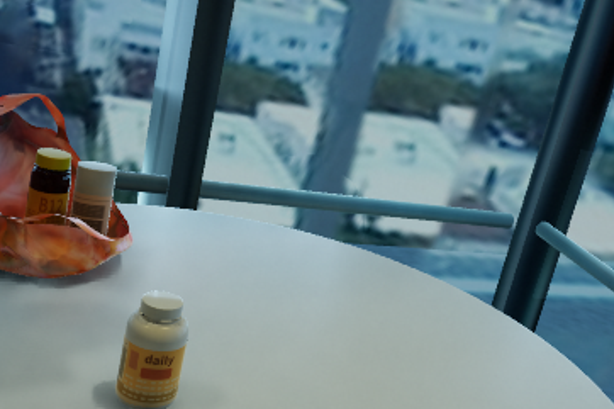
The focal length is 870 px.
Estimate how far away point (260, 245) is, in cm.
123.1
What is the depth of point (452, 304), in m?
1.20
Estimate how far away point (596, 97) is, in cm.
221.0
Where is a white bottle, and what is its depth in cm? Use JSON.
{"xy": [141, 375], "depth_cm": 76.3}
